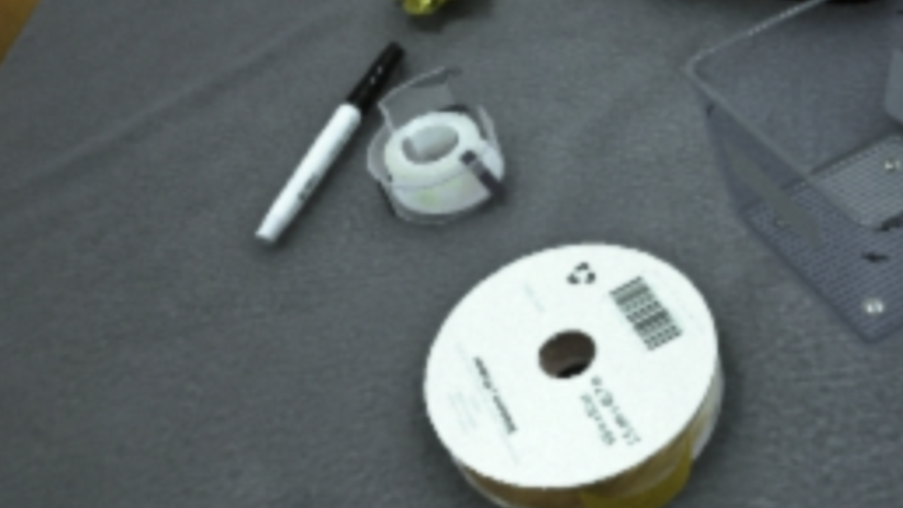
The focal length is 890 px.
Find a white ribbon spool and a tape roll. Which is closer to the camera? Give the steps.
White ribbon spool: at (593, 317), depth ≈ 30.8 cm
Tape roll: at (453, 166), depth ≈ 37.9 cm
Compare the depths: 30.8 < 37.9
Answer: white ribbon spool
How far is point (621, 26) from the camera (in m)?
0.465
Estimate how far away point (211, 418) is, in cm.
33.9
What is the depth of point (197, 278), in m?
0.396
